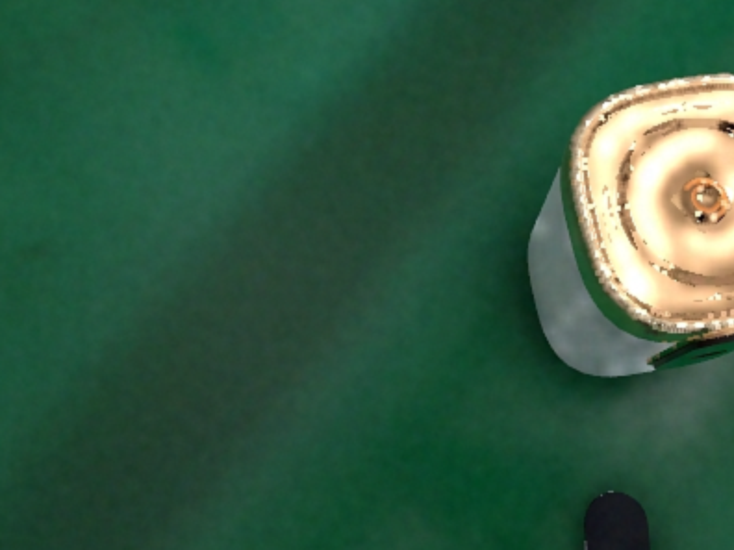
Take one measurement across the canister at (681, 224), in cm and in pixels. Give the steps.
Physical size ≈ 5.4 cm
Opposite edges: (650, 83), (712, 358)
Apparent size = √((712 − 650)² + (358 − 83)²) = 282 px
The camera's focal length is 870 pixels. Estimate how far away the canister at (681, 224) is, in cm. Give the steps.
Distance = focal length × physical size ÷ apparent size = 870 × 5.4 ÷ 282 = 16.7 cm
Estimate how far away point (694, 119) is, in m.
0.166
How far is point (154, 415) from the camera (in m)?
0.221
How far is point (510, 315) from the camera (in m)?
0.229
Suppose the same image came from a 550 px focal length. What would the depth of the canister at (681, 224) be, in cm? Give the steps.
Distance = focal length × physical size ÷ apparent size = 550 × 5.4 ÷ 282 = 10.5 cm
